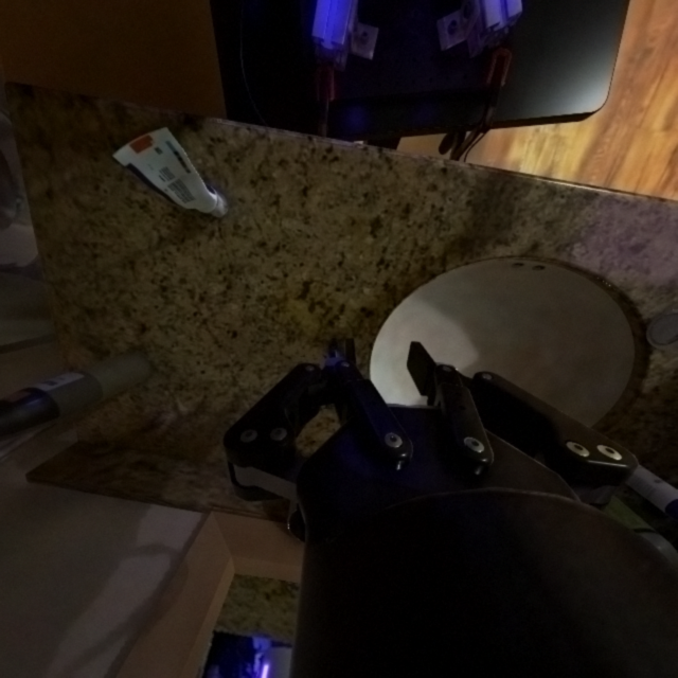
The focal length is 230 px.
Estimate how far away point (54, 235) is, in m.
0.335
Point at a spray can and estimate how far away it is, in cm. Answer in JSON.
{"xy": [70, 396], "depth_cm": 27.6}
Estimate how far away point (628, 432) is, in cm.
38.1
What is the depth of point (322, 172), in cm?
29.6
